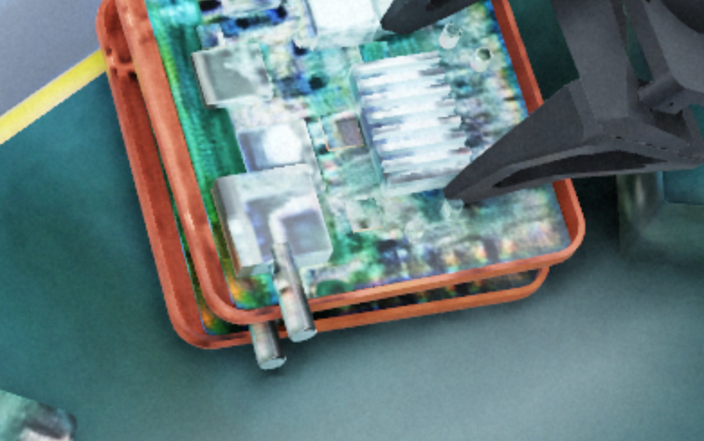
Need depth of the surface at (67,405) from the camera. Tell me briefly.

Maybe 98.0 cm.

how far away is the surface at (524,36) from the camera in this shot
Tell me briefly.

Around 107.6 cm.

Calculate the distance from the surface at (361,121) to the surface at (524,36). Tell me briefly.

About 9.1 cm, straight-line.

